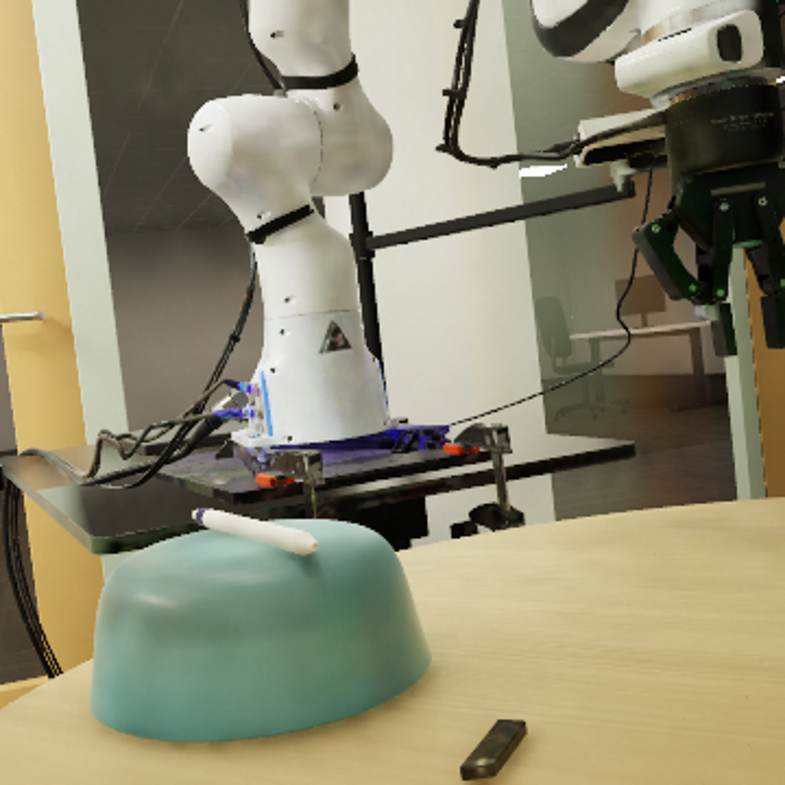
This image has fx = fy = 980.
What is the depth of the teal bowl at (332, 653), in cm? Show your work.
Physical size ~ 15.1 cm
Opposite edges: (94, 651), (416, 610)
Apparent size = sqrt((416 - 94)**2 + (651 - 610)**2) = 325 px
Distance = focal length * physical size / apparent size = 980 * 15.1 / 325 = 45.5 cm
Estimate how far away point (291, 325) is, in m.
1.076
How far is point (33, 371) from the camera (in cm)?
205.3
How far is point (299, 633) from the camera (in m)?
0.417
